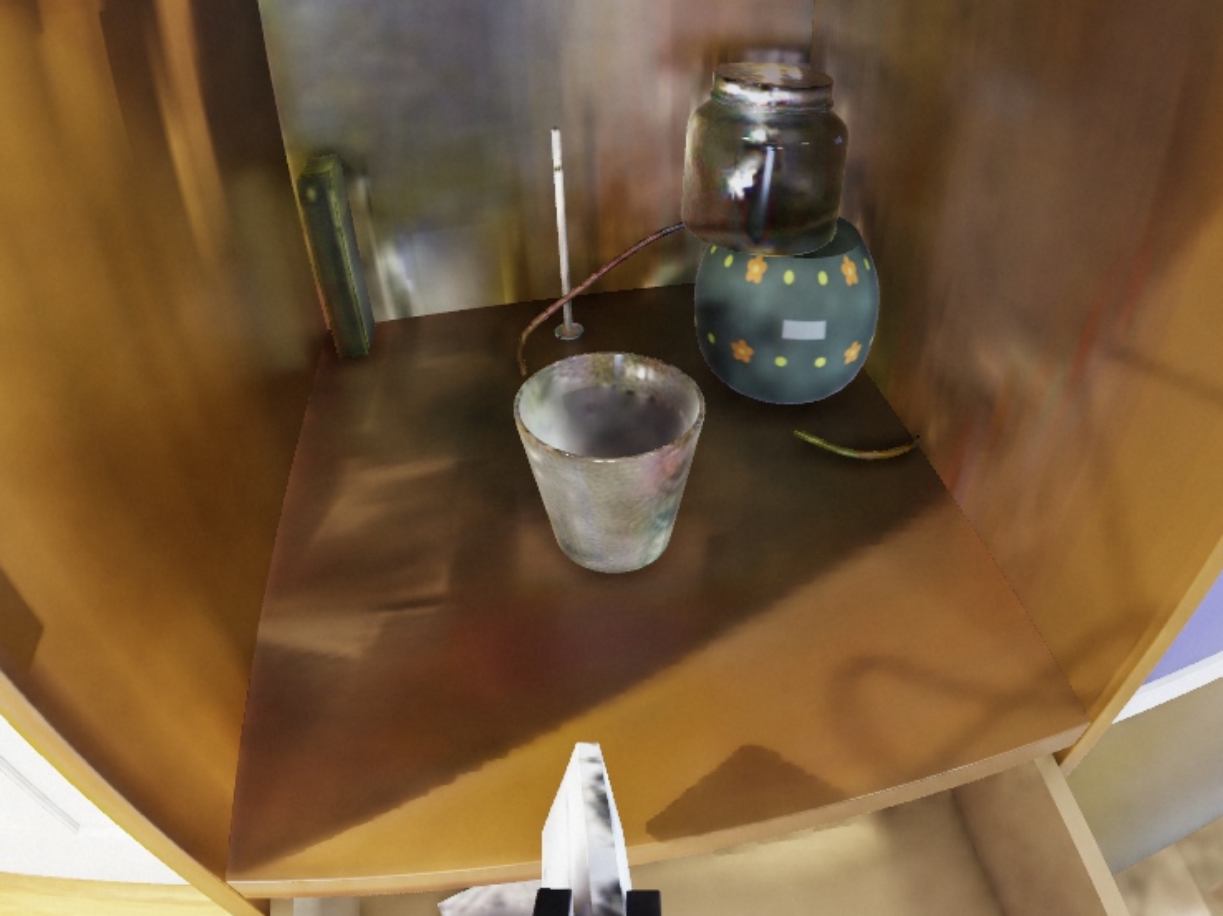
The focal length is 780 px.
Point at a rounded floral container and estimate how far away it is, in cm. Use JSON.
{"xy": [792, 358], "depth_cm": 38.5}
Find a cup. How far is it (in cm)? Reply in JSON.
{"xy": [637, 426], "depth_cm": 34.7}
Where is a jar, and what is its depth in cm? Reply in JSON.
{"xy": [751, 199], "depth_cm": 34.7}
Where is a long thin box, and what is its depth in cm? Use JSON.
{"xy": [345, 262], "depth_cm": 43.6}
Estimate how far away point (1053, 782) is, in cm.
27.8
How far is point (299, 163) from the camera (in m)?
0.433
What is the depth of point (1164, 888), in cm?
107.0
